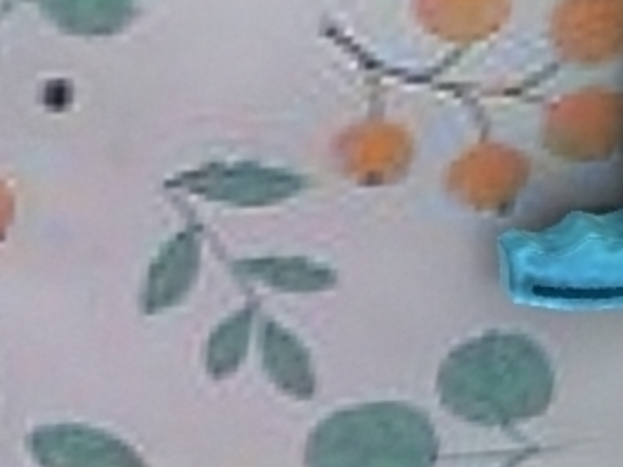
the point at (10,418) distance from viewpoint	46 cm
the point at (266,420) z distance from camera	46 cm
depth reading for the point at (235,74)	41 cm
real distance the point at (614,378) to the point at (538,297)	6 cm
the point at (538,297) camera distance	42 cm
sensor-to-point at (446,314) distance	45 cm
